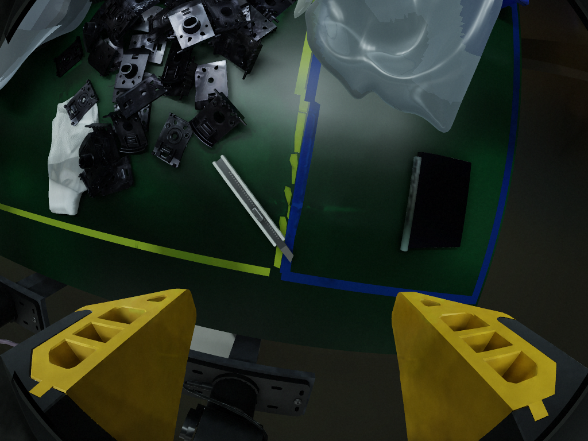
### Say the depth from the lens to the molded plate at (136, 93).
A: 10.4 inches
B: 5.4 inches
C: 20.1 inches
A: 10.4 inches

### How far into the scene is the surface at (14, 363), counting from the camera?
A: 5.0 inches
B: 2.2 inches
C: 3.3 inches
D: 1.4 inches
D: 1.4 inches

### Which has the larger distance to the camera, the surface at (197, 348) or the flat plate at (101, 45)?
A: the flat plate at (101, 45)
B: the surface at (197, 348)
B: the surface at (197, 348)

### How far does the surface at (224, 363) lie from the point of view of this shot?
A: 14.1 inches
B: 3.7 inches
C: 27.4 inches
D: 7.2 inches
A: 14.1 inches

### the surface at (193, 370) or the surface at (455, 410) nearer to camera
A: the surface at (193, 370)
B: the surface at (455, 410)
B: the surface at (455, 410)

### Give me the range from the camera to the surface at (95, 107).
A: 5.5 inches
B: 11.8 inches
B: 11.8 inches

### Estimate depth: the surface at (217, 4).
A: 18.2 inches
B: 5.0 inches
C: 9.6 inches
C: 9.6 inches

